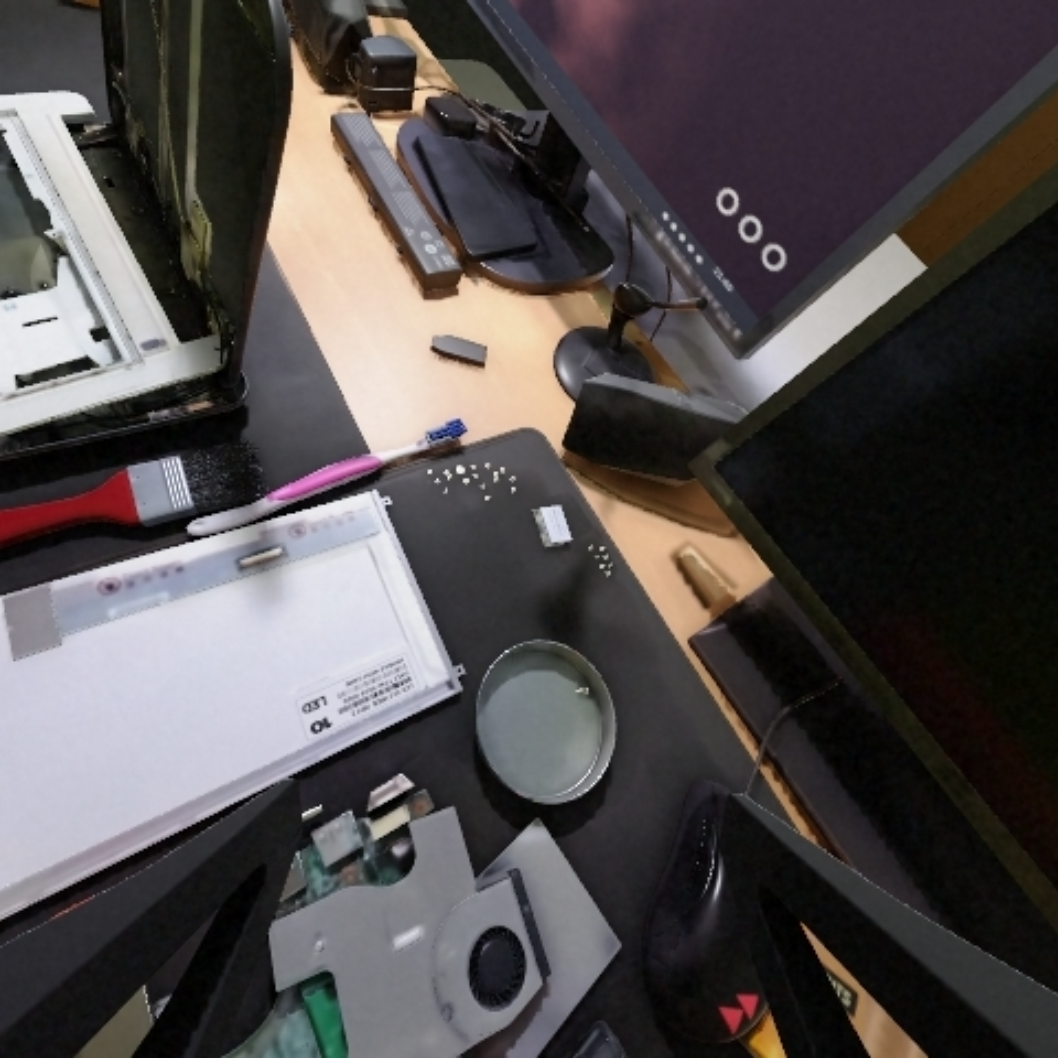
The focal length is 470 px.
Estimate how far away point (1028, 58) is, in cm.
21.8
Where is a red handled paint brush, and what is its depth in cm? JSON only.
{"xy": [173, 488], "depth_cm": 27.8}
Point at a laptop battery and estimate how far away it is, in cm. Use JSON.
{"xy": [417, 225], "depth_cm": 41.2}
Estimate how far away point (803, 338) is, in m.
0.632
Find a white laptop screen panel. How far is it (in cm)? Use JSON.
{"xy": [236, 697], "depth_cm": 25.1}
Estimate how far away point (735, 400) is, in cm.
54.3
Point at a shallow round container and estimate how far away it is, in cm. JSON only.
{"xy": [534, 717], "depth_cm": 29.3}
